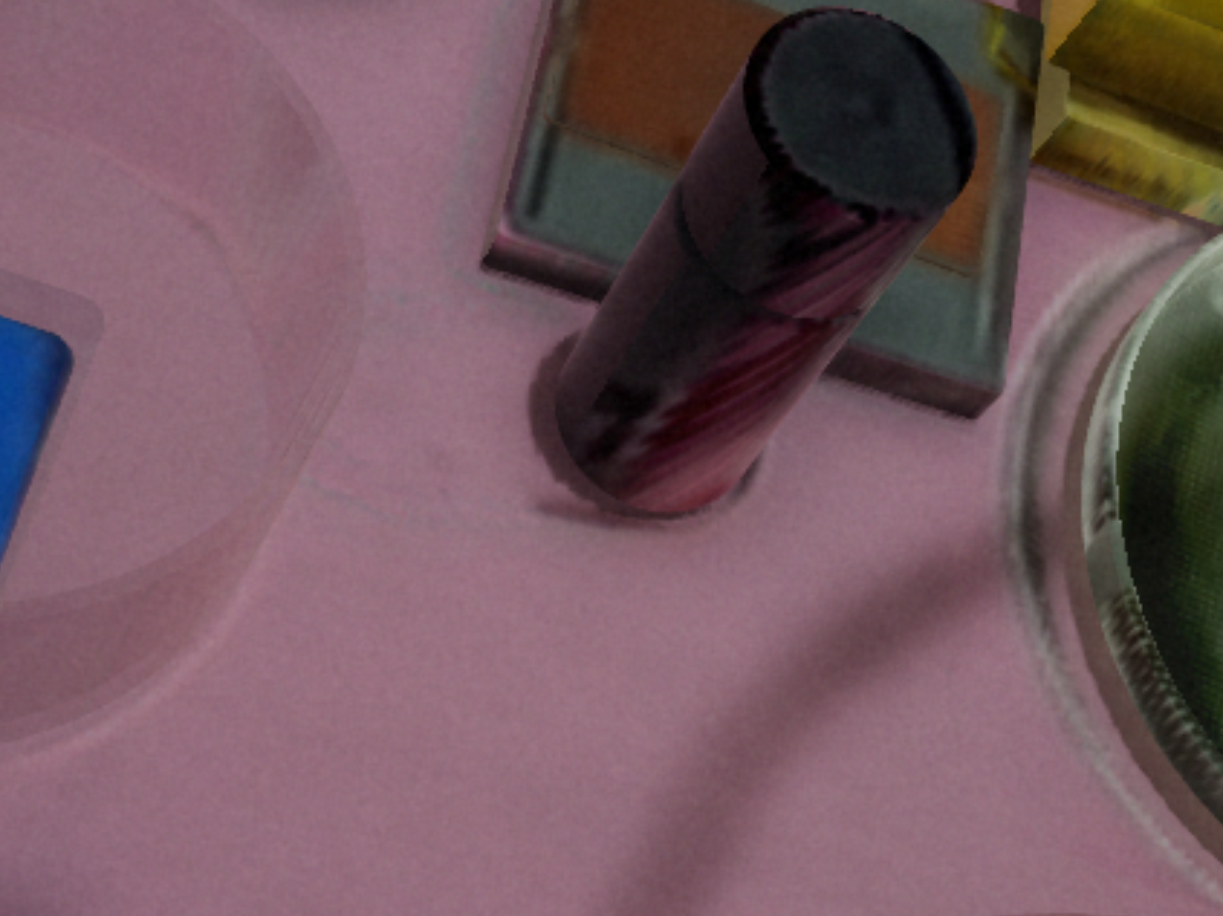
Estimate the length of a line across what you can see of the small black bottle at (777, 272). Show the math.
Real size ≈ 1.8 cm
Edge pixels: (662, 204), (858, 321)
Size in the image = √((858 - 662)² + (321 - 204)²) = 228 px
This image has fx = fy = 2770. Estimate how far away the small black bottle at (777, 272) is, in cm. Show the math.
Distance from the camera = focal length · real size / size in the image = 2770 · 1.8 / 228 = 21.9 cm
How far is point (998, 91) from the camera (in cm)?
27.2
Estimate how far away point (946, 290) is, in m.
0.258
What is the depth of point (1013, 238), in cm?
26.4
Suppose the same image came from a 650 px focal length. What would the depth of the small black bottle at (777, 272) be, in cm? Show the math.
Distance from the camera = focal length · real size / size in the image = 650 · 1.8 / 228 = 5.1 cm
